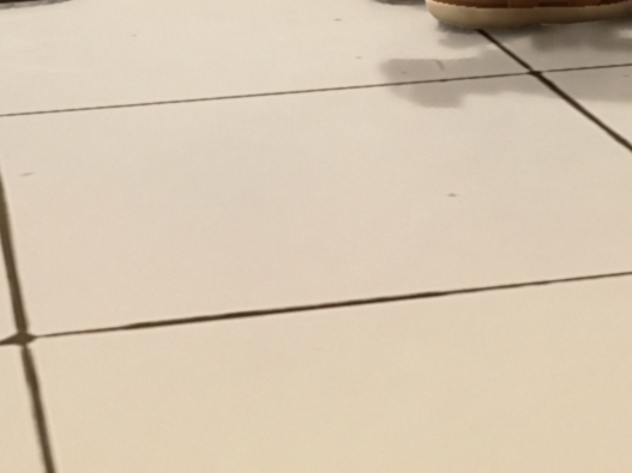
Q: Of the spot at pixel (321, 226) and the spot at pixel (519, 349), which is a longer way from the camera?
a) the spot at pixel (321, 226) b) the spot at pixel (519, 349)
A: a)
Q: Tell which is farther away: the spot at pixel (374, 80) or the spot at pixel (251, 347).
a) the spot at pixel (374, 80) b) the spot at pixel (251, 347)
A: a)
Q: Which one is more distant from the lens: the spot at pixel (271, 71) or the spot at pixel (144, 309)?
a) the spot at pixel (144, 309) b) the spot at pixel (271, 71)
A: b)
Q: Find the distance between the spot at pixel (90, 329) and the camera.
a) 26.9 cm b) 72.0 cm c) 16.4 cm d) 44.0 cm
A: b)
Q: Could you tell me how far apart the spot at pixel (321, 226) and the spot at pixel (251, 347) really are?
a) 22.2 cm b) 13.2 cm c) 37.4 cm
A: b)
Q: Please determine how far apart the spot at pixel (271, 71) and the spot at pixel (519, 349) are.
a) 12.4 cm b) 22.6 cm c) 41.0 cm d) 6.9 cm
A: c)
